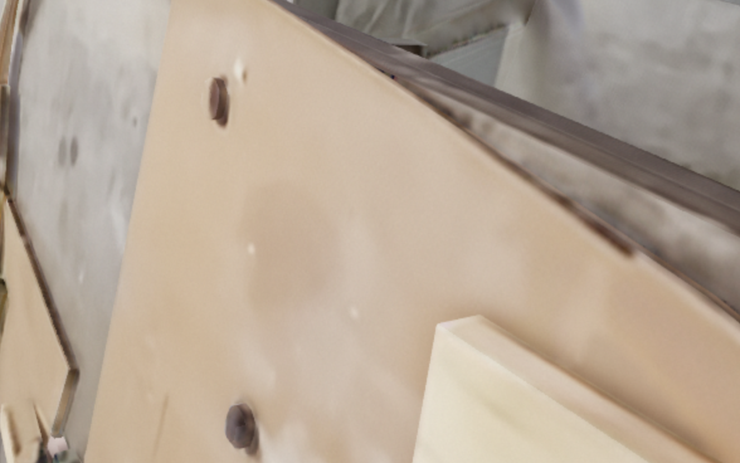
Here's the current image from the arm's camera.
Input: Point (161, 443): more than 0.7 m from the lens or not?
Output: No.
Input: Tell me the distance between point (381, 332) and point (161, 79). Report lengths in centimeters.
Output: I get 19.2 cm.
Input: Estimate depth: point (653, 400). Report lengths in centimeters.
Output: Close to 20.5 cm.
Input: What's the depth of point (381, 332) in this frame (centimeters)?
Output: 28.7 cm from the camera.
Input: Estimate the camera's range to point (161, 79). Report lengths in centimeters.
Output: Close to 40.7 cm.
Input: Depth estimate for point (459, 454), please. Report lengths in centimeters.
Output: 23.5 cm from the camera.
